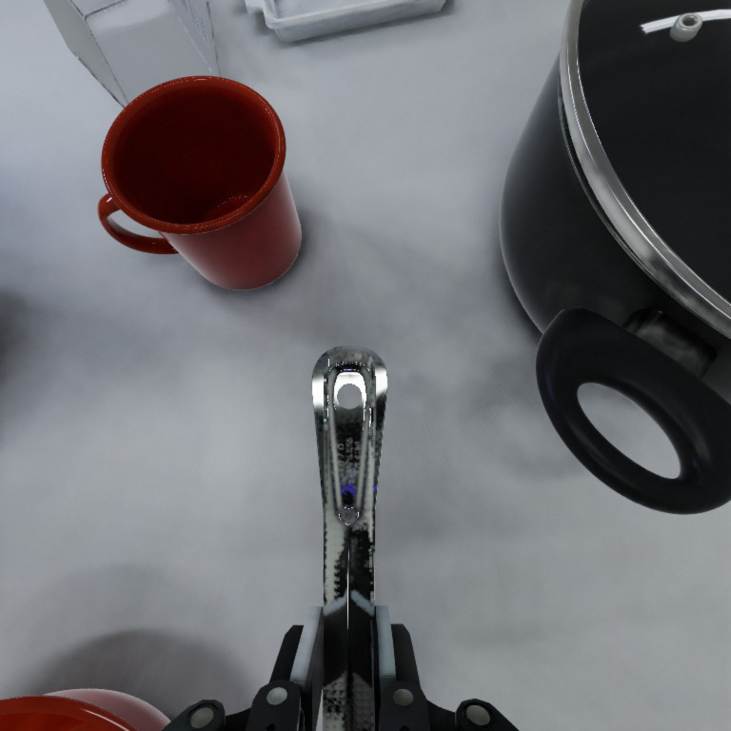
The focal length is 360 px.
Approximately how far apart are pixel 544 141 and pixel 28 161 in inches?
14.26

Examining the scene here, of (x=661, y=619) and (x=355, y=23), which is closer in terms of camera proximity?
(x=661, y=619)

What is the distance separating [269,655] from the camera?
0.657 feet

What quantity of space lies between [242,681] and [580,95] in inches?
12.56

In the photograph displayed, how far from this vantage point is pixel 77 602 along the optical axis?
0.207 m

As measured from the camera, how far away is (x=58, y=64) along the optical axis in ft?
0.966

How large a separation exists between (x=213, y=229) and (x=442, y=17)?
299mm

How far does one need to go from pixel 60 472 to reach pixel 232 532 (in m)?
0.116

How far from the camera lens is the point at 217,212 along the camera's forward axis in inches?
10.22

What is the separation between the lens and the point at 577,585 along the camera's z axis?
207 mm

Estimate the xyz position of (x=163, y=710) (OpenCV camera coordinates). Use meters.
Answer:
(-0.110, 0.188, 0.195)

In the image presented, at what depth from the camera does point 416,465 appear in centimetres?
22.2

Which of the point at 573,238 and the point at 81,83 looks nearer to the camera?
the point at 573,238

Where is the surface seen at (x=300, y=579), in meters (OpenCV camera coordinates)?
(-0.038, 0.125, 0.209)

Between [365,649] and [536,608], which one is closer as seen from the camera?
[365,649]

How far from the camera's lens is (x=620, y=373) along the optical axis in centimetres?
12.5

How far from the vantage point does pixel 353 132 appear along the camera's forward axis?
0.277 meters

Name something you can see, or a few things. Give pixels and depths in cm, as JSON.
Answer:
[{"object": "large silver spoon", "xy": [345, 454], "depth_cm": 13.3}, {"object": "black pot", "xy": [584, 280], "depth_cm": 16.2}, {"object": "red cup", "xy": [209, 177], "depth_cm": 24.0}]
